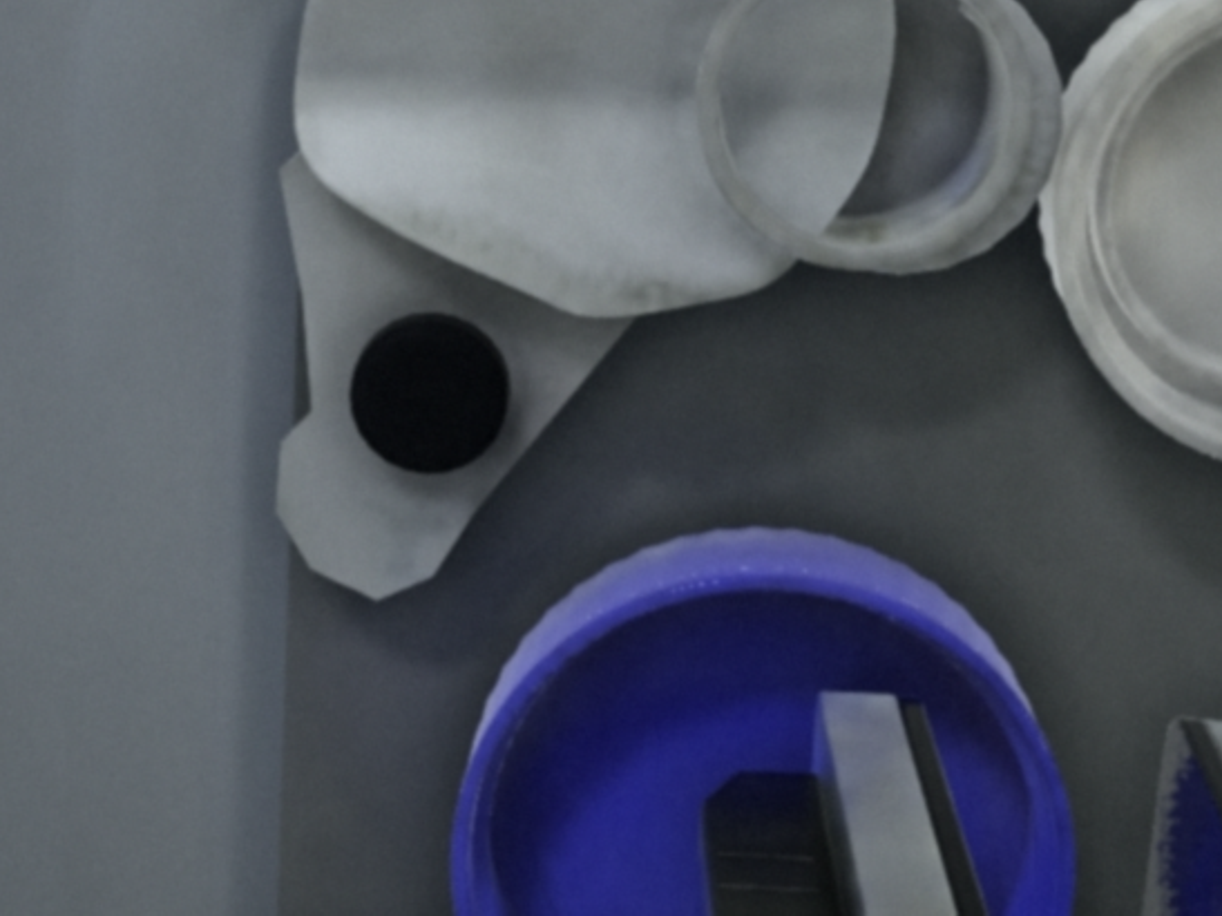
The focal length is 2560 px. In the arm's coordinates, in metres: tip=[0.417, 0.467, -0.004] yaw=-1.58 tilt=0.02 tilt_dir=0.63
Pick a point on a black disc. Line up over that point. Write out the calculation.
Black disc: pixel (416, 416)
Going straight down, the gripper lands at: (1002, 776)
Error right in the picture ≈ -0.040 m
Error up in the picture ≈ 0.025 m
Picture right, in the arm's axes = (cos(yaw), sin(yaw)) = (cos(-1.58), sin(-1.58)) = (-0.009, -1.000)
Picture up, in the arm's axes = (-sin(yaw), cos(yaw)) = (1.000, -0.009)
Move = error right × picture right + error up × picture up = -0.040 × (-0.009, -1.000) + 0.025 × (1.000, -0.009) = (0.025, 0.040) m
Goal = tip + move = (0.417, 0.467) + (0.025, 0.040) = (0.442, 0.507) m
Distance to move = √(0.025² + 0.040²) = 0.047 m
Lined up before the move (within 0.02 m)? 0.047 ≥ 0.02, so no
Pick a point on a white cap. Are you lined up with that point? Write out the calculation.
White cap: pixel (1218, 164)
Going straight down, the gripper lands at: (1002, 776)
Error right in the picture ≈ 0.011 m
Error up in the picture ≈ 0.043 m
Picture right, in the arm's axes = (cos(yaw), sin(yaw)) = (cos(-1.58), sin(-1.58)) = (-0.009, -1.000)
Picture up, in the arm's axes = (-sin(yaw), cos(yaw)) = (1.000, -0.009)
Move = error right × picture right + error up × picture up = 0.011 × (-0.009, -1.000) + 0.043 × (1.000, -0.009) = (0.043, -0.011) m
Goal = tip + move = (0.417, 0.467) + (0.043, -0.011) = (0.460, 0.456) m
Distance to move = √(0.043² + (-0.011)²) = 0.044 m
Lined up (within 0.02 m)? 0.044 ≥ 0.02, so no
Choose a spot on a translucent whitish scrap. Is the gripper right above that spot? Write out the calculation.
Translucent whitish scrap: pixel (535, 90)
Going straight down, the gripper lands at: (1002, 776)
Error right in the picture ≈ -0.033 m
Error up in the picture ≈ 0.046 m
Picture right, in the arm's axes = (cos(yaw), sin(yaw)) = (cos(-1.58), sin(-1.58)) = (-0.009, -1.000)
Picture up, in the arm's axes = (-sin(yaw), cos(yaw)) = (1.000, -0.009)
Move = error right × picture right + error up × picture up = -0.033 × (-0.009, -1.000) + 0.046 × (1.000, -0.009) = (0.046, 0.033) m
Goal = tip + move = (0.417, 0.467) + (0.046, 0.033) = (0.463, 0.500) m
Distance to move = √(0.046² + 0.033²) = 0.057 m
Lined up (within 0.02 m)? 0.057 ≥ 0.02, so no
